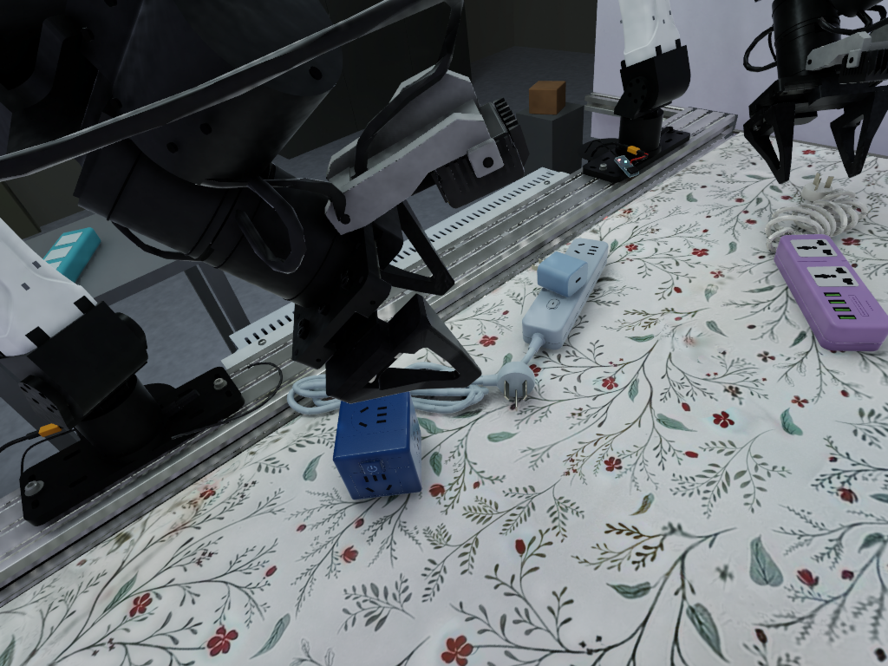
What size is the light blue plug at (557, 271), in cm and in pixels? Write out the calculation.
True span ~ 5.4 cm
Opposite edges: (539, 264), (585, 282)
Apparent span = sqrt((585 - 539)**2 + (282 - 264)**2) = 49 px
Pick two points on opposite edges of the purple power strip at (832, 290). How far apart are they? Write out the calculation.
True span ~ 6.1 cm
Opposite edges: (803, 312), (856, 273)
Apparent span = sqrt((856 - 803)**2 + (312 - 273)**2) = 66 px
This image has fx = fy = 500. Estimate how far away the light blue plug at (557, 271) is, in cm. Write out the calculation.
Depth = focal length * true span / apparent span = 500 * 5.4 / 49 = 55.1 cm
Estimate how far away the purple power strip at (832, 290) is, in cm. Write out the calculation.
Depth = focal length * true span / apparent span = 500 * 6.1 / 66 = 46.2 cm
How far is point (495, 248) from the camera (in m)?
0.670
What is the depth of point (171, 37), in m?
0.139
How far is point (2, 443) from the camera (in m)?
1.609
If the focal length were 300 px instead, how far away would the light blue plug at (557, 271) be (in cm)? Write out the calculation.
Depth = focal length * true span / apparent span = 300 * 5.4 / 49 = 33.1 cm
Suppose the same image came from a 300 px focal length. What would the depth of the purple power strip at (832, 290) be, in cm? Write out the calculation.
Depth = focal length * true span / apparent span = 300 * 6.1 / 66 = 27.7 cm
